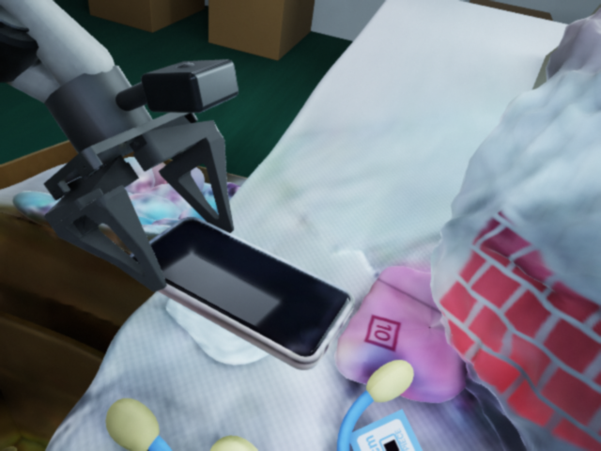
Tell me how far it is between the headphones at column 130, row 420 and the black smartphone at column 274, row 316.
About 12.0 centimeters
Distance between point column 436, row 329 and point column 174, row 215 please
About 58.6 centimeters
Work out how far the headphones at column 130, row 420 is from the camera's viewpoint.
About 32.8 centimeters
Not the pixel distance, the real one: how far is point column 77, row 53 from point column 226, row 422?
About 28.9 centimeters
